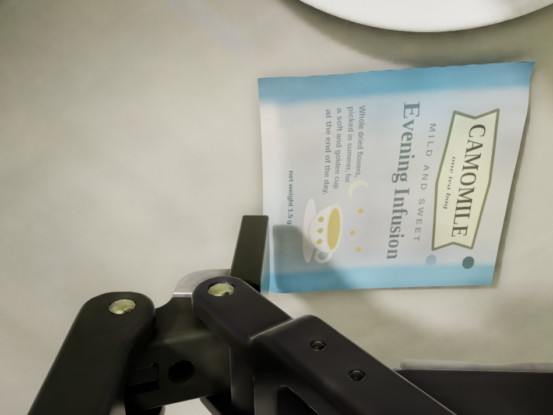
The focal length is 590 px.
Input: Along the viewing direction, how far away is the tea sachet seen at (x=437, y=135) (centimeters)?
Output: approx. 16.6 cm
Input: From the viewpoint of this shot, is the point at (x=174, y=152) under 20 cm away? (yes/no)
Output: yes
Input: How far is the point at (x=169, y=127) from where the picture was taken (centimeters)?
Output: approx. 16.0 cm
